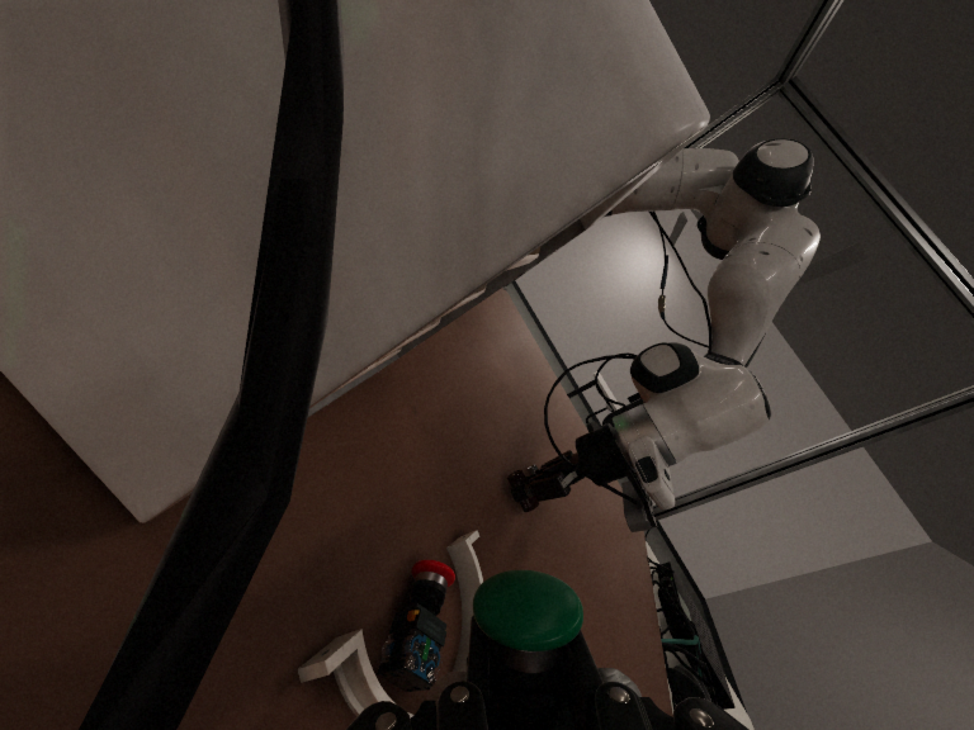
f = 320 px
For alignment with the red push button at (422, 663), the direction of travel is left.
In the wrist camera view, aligning the jaws with the white pipe clamp at (365, 691) takes a move of 9.1 cm left and 8.7 cm down.
From the wrist cam's viewpoint, getting the tool on the red push button at (422, 663) means going down.
